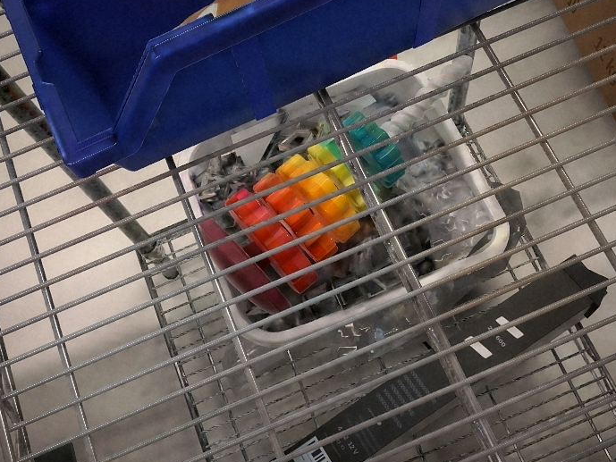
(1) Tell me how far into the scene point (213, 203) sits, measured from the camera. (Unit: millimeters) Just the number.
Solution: 1006
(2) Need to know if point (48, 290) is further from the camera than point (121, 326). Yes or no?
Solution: no
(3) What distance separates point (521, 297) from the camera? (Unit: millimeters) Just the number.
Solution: 922
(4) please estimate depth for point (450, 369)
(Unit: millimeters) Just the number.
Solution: 449
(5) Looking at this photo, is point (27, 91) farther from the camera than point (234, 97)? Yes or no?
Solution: yes
